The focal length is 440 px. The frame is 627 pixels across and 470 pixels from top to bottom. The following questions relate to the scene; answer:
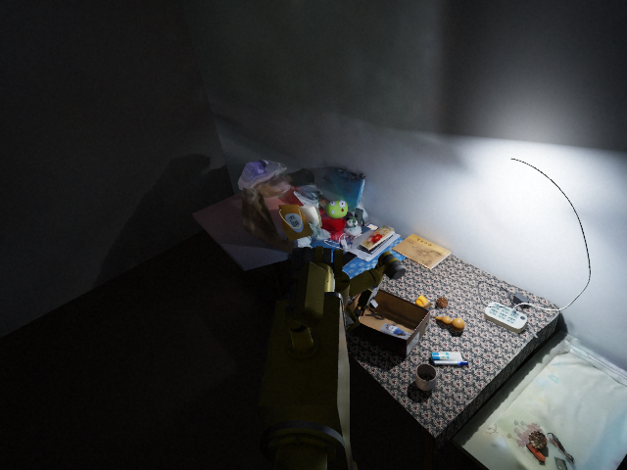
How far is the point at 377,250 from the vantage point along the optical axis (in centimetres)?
237.7

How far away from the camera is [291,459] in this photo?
2.733 feet

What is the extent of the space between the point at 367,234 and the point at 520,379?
3.465 ft

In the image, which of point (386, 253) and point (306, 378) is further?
point (386, 253)

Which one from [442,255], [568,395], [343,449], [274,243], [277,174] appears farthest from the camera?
[277,174]

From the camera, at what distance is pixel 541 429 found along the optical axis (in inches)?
63.61

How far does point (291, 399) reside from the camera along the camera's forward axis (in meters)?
0.883

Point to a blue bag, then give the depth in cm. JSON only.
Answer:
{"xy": [333, 184], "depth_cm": 275.5}

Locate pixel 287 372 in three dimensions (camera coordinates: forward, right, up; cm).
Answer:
(93.5, -5.5, -29.3)

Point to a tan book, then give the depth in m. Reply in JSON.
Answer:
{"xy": [413, 242], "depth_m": 2.367}

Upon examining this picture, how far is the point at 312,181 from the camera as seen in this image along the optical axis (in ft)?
9.050

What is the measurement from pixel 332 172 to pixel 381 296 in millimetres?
987

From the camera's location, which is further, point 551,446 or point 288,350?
point 551,446

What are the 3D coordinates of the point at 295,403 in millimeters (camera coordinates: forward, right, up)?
(873, -36, -336)

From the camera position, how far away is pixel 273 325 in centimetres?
104.8

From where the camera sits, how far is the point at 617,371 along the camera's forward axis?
5.703 feet

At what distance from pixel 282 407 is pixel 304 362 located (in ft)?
0.355

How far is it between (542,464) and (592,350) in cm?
59.6

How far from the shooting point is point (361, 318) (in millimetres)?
1993
